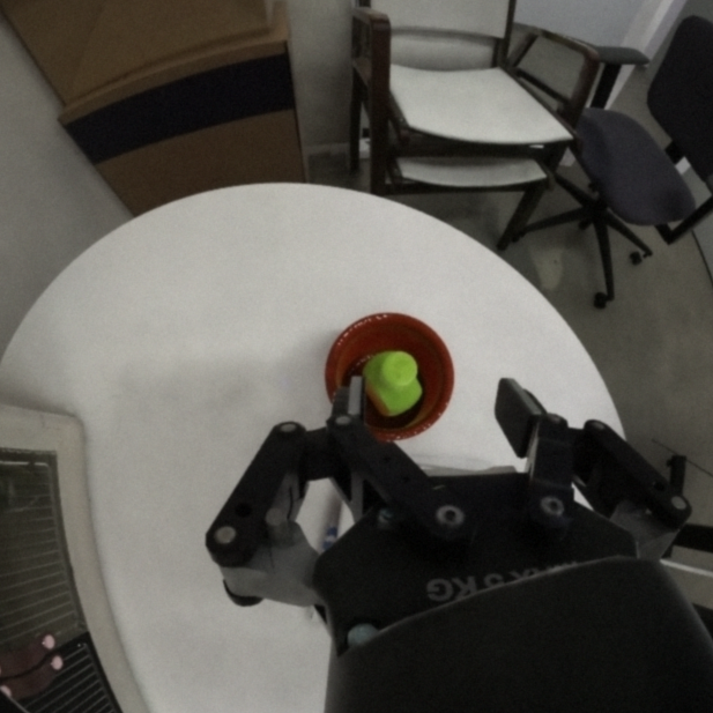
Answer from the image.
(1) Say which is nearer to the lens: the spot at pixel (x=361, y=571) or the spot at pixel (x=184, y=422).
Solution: the spot at pixel (x=361, y=571)
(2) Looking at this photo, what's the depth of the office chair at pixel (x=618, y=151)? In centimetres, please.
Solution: about 73.2 cm
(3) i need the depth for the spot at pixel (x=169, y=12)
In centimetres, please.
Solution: about 37.3 cm
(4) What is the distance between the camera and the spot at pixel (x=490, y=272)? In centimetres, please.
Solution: about 35.1 cm
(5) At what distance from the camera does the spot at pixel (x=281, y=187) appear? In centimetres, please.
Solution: about 38.0 cm
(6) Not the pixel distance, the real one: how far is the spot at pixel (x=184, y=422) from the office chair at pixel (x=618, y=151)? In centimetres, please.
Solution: about 126.3 cm
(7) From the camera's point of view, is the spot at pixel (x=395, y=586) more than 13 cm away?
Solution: no
